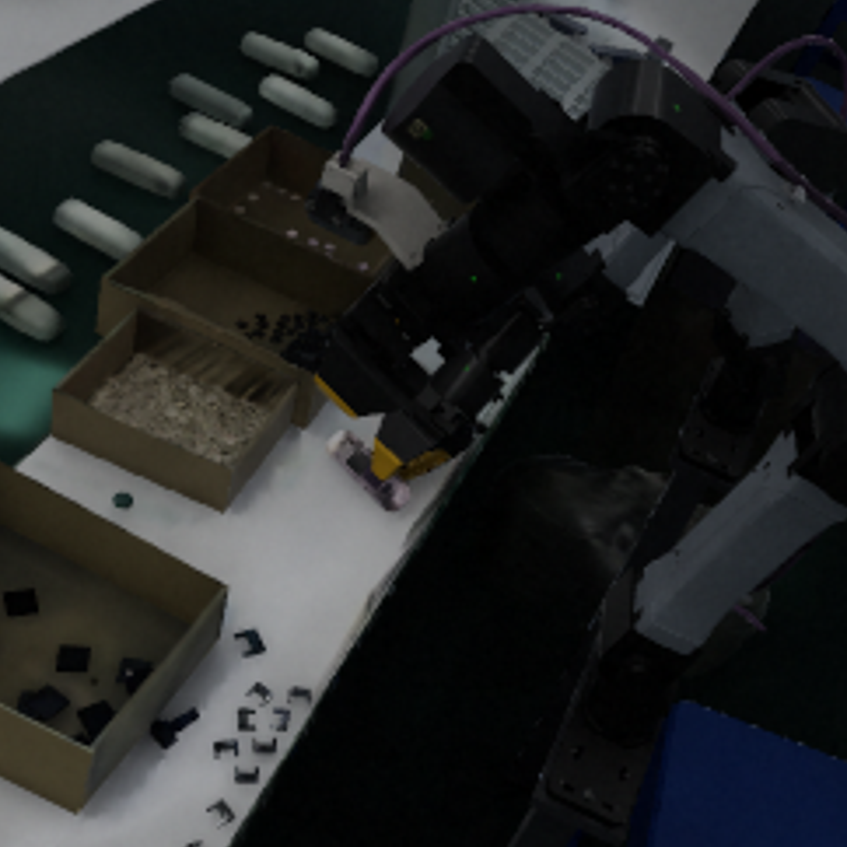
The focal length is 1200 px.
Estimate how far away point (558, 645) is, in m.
2.12
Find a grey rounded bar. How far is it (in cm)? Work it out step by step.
Pixel: (155, 180)
Edges: (94, 149), (185, 190)
Size in the image = √((185 - 94)² + (190 - 149)²) = 100 px
True size ≈ 10.4 cm
Distance = focal length · true size / size in the image = 1200 · 10.4 / 100 = 124.8 cm
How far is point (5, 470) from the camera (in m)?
0.92
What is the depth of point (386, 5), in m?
1.83
